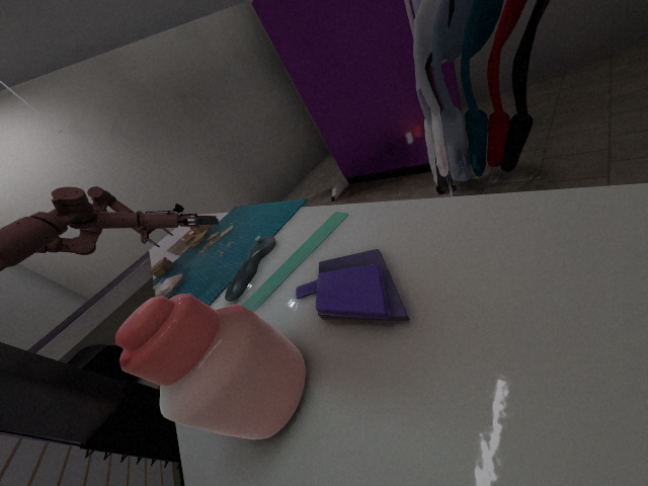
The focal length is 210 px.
The green ruler at 279,275 lies at roughly 366 millimetres from the camera.
Of the two, the spot at 215,220 and the whitish faceted block at 171,286, the one nearest the camera is the whitish faceted block at 171,286.
A straight line from the pink bottle at 228,395 to the whitish faceted block at 171,286 would be 574 millimetres long.
The photo places the pink bottle at 228,395 at a depth of 145 millimetres.
The z-distance from the camera to the spot at 485,238 is 214 millimetres.
The distance from the camera to the spot at 329,469 is 151 millimetres.
